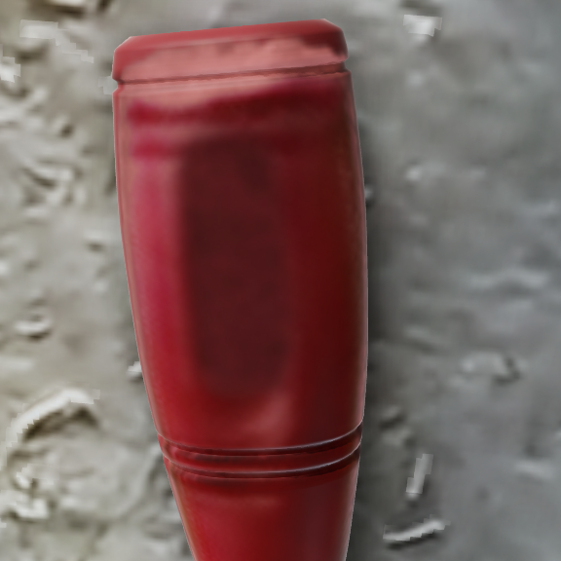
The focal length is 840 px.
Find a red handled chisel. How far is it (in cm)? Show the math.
Pixel: (281, 320)
Edges: (130, 306), (368, 286)
Span in the image = √((368 - 130)² + (306 - 286)²) = 239 px
True span ≈ 3.5 cm
Depth = focal length × true span / span in the image = 840 × 3.5 / 239 = 12.3 cm
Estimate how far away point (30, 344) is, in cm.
15.1
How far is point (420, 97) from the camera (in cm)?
13.6
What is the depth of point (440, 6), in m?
0.132
